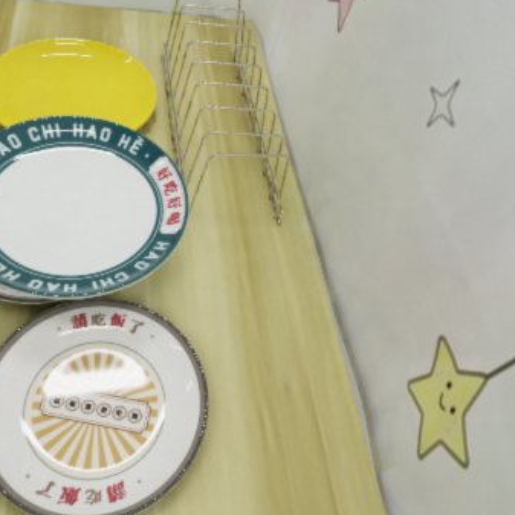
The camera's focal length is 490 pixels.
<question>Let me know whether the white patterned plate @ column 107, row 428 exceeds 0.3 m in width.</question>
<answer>no</answer>
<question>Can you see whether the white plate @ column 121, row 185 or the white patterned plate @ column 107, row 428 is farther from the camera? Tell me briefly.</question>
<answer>The more distant is the white plate.</answer>
